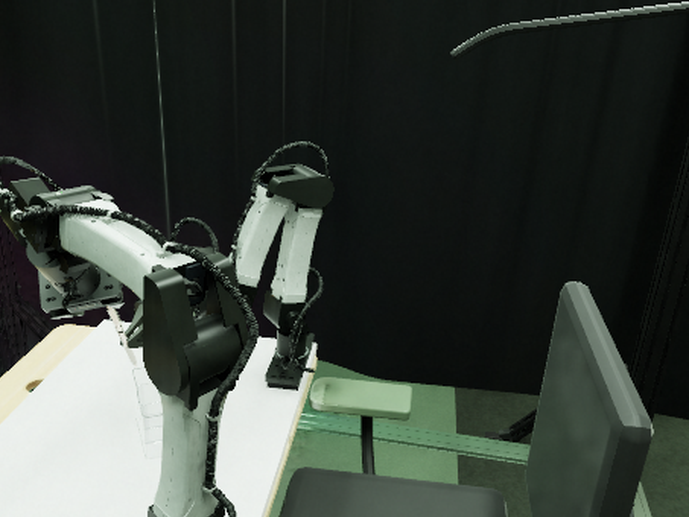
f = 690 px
Q1. In this picture, how far from the camera is the point at (686, 180) (m)? Reply in plain English.
A1. 1.77 m.

Q2. Find the distance between the point at (384, 253) and the point at (511, 497). Measure in m. Reply in plain English.
A2. Around 0.91 m.

Q3. Does the point at (384, 253) lie farther from the camera than the point at (565, 295)? (yes/no)
A3. Yes

Q4. does the camera sit more than 2.3 m from the point at (537, 472)
(yes/no)
A4. No

Q5. I'm trying to tell which is farther from the camera, the point at (283, 195) or the point at (511, 497). Reply in plain English.
A5. The point at (511, 497) is farther.

